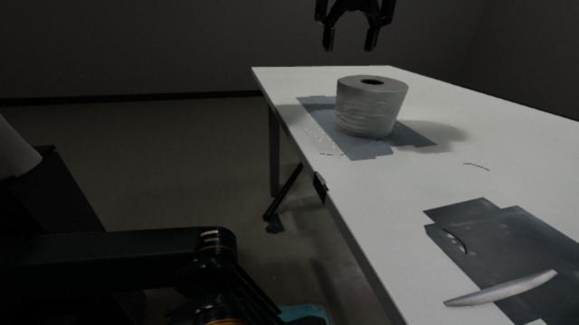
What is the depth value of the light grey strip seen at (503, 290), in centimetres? It's 20cm away.
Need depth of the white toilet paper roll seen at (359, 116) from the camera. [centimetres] It's roughly 43cm from the lens.
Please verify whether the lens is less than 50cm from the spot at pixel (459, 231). yes
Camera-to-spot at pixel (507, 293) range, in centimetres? I'd say 20cm.
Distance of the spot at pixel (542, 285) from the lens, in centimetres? It's 21cm away.
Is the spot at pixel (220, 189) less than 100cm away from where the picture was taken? no
